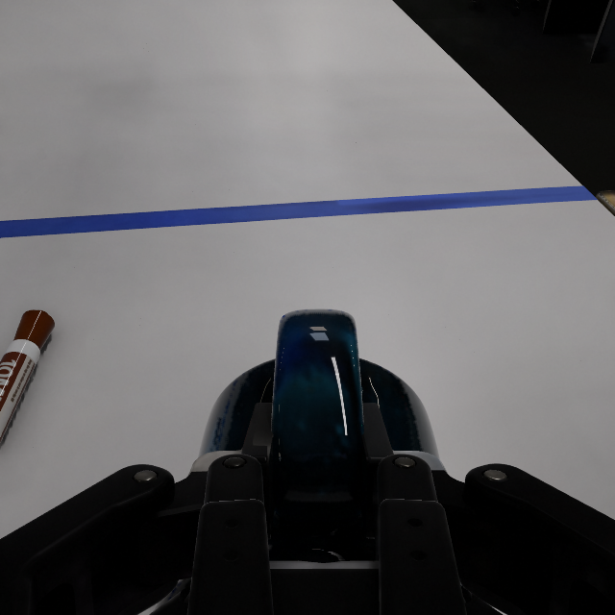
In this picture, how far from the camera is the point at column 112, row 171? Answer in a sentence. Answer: Its depth is about 511 millimeters.
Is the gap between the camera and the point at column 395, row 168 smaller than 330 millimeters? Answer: No
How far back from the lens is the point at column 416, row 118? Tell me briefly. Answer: Maybe 613 millimeters.
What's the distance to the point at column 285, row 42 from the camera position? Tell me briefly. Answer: 788 millimeters, roughly.
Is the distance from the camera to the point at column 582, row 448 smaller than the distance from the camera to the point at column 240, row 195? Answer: Yes
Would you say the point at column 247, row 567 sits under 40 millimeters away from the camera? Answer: No
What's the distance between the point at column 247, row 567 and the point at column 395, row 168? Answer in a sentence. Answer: I get 479 millimeters.
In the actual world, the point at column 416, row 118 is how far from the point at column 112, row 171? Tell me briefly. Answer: Looks like 314 millimeters.
